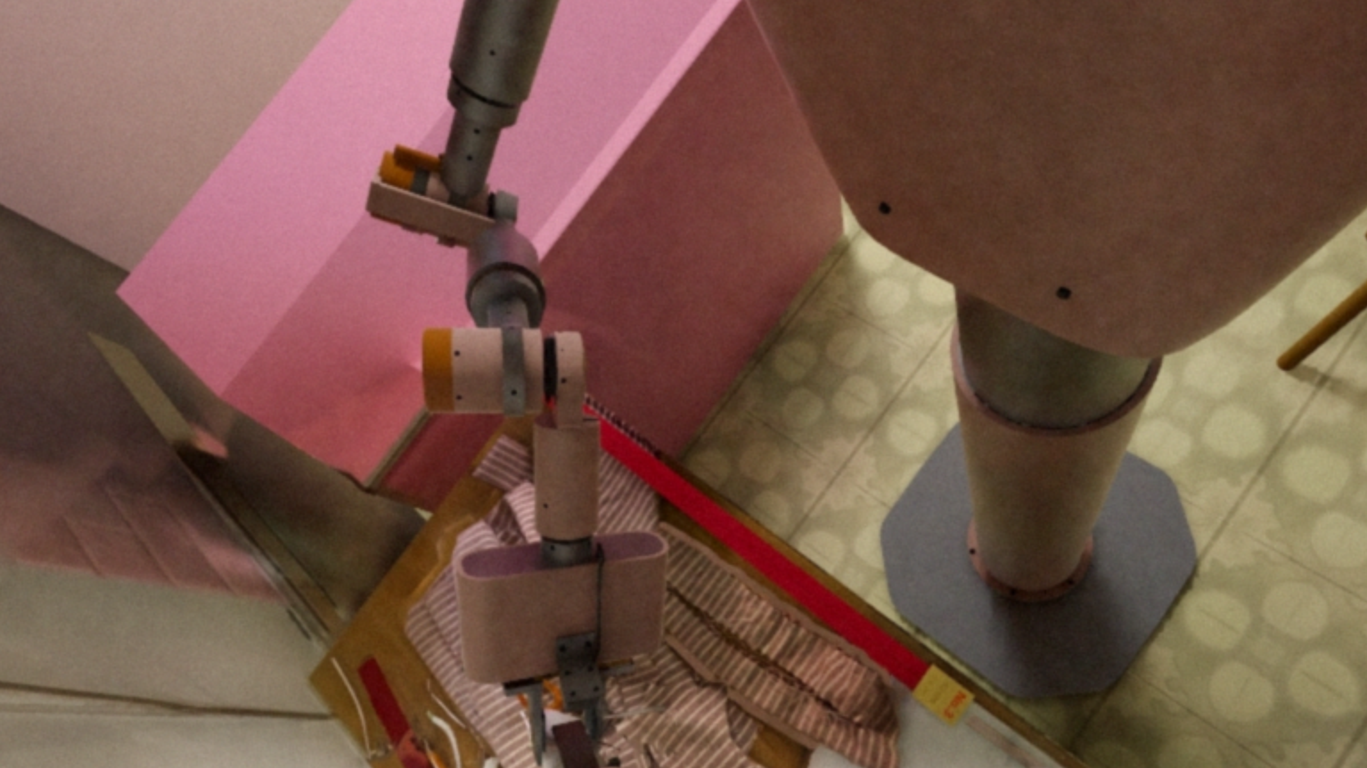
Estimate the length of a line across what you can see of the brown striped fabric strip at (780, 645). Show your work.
Actual size ≈ 9.9 cm
Opposite edges: (741, 705), (802, 613)
Size in pixels = √((802 − 741)² + (705 − 613)²) = 110 px
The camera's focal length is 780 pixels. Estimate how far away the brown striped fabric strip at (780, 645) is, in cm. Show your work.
Depth = focal length × actual size / size in pixels = 780 × 9.9 / 110 = 70.2 cm
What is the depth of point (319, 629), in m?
0.988
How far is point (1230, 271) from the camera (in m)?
0.315
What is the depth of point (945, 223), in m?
0.409
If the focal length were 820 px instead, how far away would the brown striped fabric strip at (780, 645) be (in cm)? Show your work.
Depth = focal length × actual size / size in pixels = 820 × 9.9 / 110 = 73.8 cm
